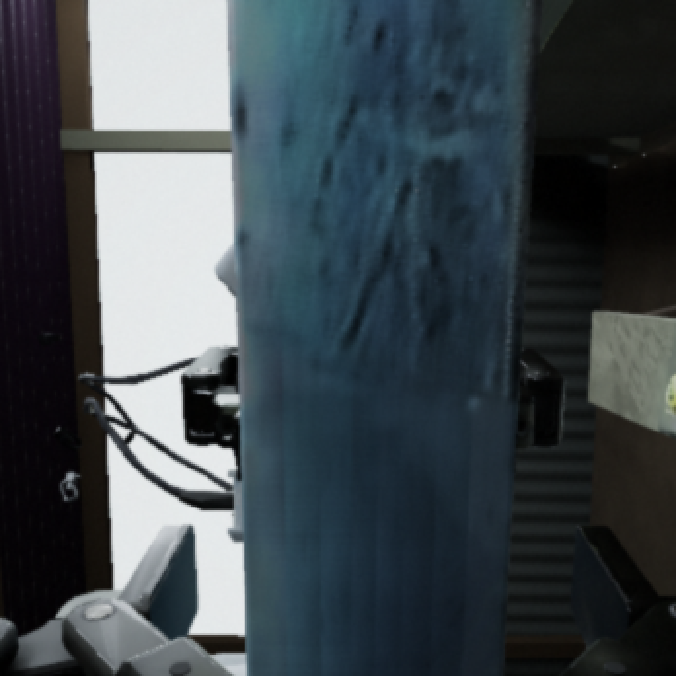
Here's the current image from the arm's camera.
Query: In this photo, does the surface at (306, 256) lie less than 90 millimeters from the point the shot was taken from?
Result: Nope
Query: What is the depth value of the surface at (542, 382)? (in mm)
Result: 286 millimeters
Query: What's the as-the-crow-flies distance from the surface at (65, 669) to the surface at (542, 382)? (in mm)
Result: 201 millimeters
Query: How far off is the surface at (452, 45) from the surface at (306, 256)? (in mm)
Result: 61 millimeters
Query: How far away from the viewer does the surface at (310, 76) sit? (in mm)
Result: 197 millimeters
